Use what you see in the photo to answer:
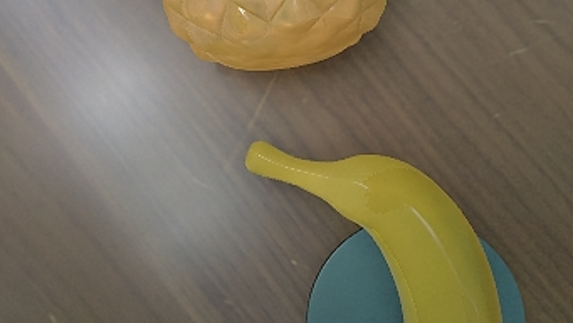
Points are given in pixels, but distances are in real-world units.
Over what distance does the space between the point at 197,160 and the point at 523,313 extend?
0.15m

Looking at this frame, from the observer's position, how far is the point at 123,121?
0.24 metres

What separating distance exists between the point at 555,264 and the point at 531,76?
78 mm

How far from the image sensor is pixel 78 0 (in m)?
0.23

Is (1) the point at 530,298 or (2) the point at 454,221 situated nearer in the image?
(2) the point at 454,221

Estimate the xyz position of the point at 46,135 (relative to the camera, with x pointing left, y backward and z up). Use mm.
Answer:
(102, -234, 11)

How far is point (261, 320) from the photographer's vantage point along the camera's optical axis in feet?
0.81

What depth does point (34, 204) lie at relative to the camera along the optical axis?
0.23 m

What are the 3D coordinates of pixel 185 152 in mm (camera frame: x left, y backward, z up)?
(43, -240, 4)

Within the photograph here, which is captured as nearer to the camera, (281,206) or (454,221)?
(454,221)

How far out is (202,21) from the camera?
6.77 inches

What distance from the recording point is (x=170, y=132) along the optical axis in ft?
0.78

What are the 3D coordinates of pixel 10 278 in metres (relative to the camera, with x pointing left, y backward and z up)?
(0.117, -0.235, -0.050)

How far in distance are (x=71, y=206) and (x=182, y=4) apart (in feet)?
0.35

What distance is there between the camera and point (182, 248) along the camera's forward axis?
24.1 cm

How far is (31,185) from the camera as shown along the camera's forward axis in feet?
0.77

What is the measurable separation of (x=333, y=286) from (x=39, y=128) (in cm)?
13.9

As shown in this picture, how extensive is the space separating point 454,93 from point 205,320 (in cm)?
14.0

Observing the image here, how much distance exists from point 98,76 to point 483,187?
6.57 inches

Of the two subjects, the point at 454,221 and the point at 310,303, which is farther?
the point at 310,303

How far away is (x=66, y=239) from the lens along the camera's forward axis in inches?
9.30
